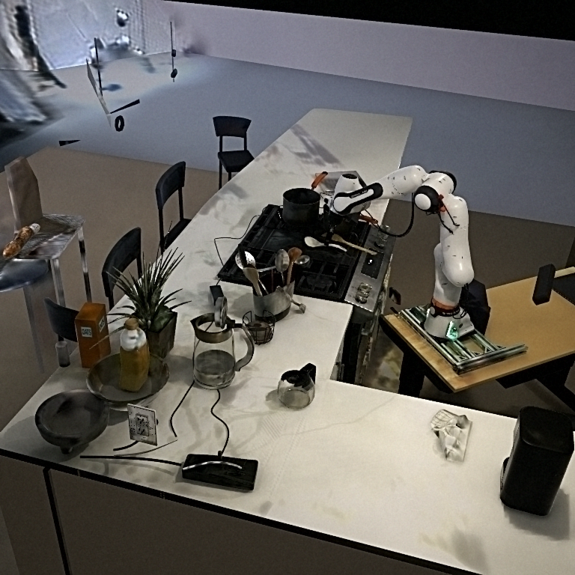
1. How far away from the viewer does the black chair seen at (231, 162) sit in feet?
15.4 ft
2. For this image, determine the depth of the black power strip seen at (203, 471). In feet, please.
6.2 ft
3. Would you say the stone mortar seen at (75, 414) is behind the black box seen at (545, 473), depth-wise, from the camera's view?
Yes
4. How much distance separates the camera from the glass kettle seen at (211, 367) in feet?
7.2 ft
5. How far away from the viewer does the potted plant seen at (153, 320) sit in feet?
7.5 ft
6. Looking at this photo, what's the depth of the spot at pixel (55, 515) in feet?
6.8 ft
7. What's the spatial distance between the black power strip seen at (203, 471) and the potted plant seen at (153, 320) in feet?
2.0 ft
8. How far are the black chair seen at (231, 162) and the glass kettle seen at (211, 367) from each other in feet?
9.0 ft
